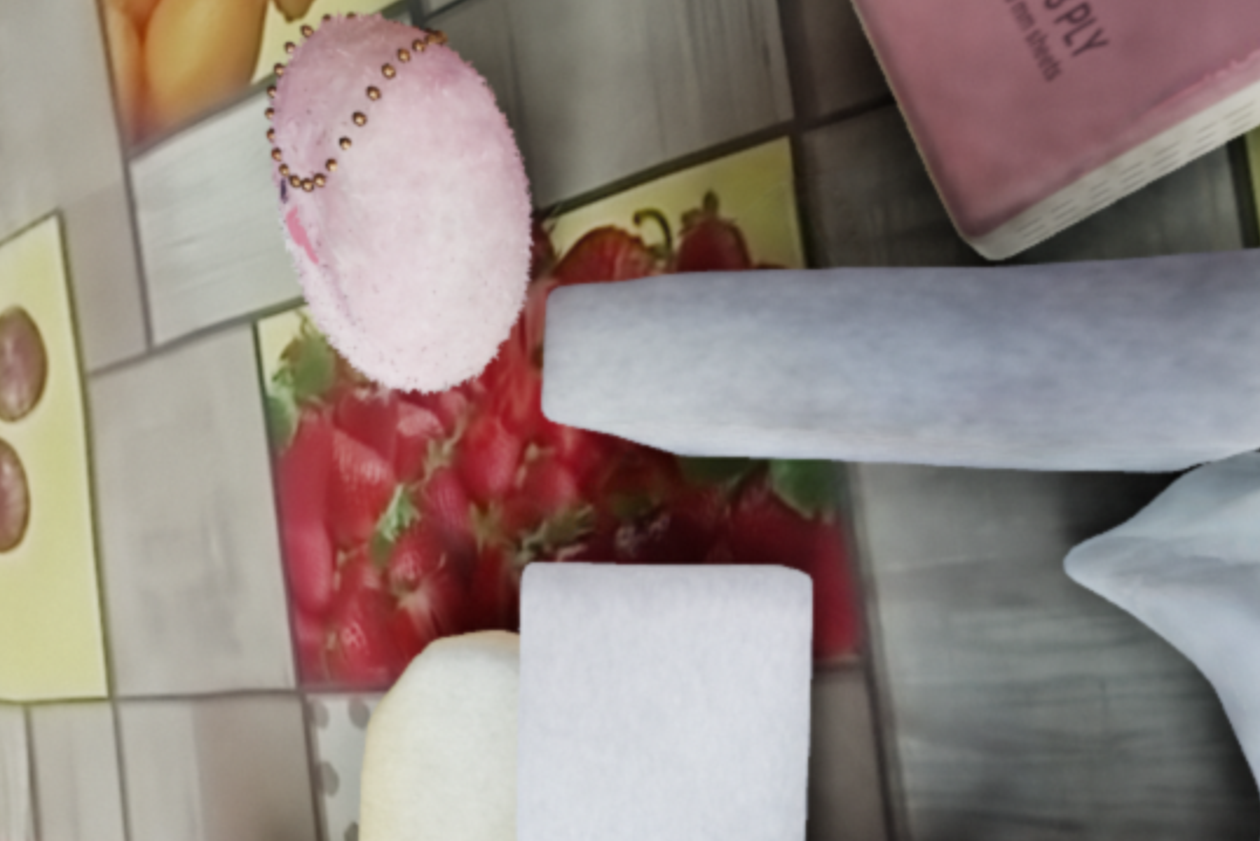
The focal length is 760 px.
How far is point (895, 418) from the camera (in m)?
0.09
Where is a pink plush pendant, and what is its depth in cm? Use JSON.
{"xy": [378, 216], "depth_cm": 12.7}
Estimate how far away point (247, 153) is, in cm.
21.1
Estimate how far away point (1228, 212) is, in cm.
12.0
